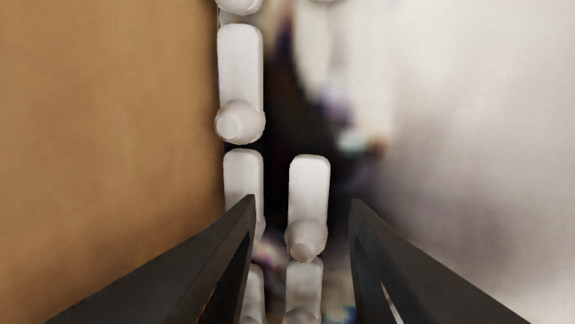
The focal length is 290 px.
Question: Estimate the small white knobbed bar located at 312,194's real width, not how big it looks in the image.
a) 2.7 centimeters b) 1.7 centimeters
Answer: b) 1.7 centimeters

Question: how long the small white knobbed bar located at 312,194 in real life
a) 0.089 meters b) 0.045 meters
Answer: b) 0.045 meters

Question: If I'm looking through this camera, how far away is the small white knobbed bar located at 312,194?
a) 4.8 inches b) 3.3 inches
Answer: a) 4.8 inches

